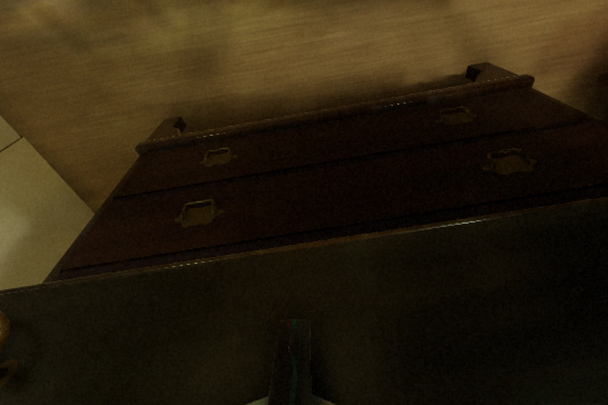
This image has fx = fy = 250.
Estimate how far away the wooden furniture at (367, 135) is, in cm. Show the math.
True span ≈ 96.5 cm
Endpoints: (129, 176), (557, 103)
Span in the image = √((557 - 129)² + (176 - 103)²) = 434 px
Depth = focal length × true span / span in the image = 250 × 96.5 / 434 = 55.6 cm
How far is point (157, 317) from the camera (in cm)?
12.6
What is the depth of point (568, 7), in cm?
68.3
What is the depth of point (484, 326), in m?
0.103
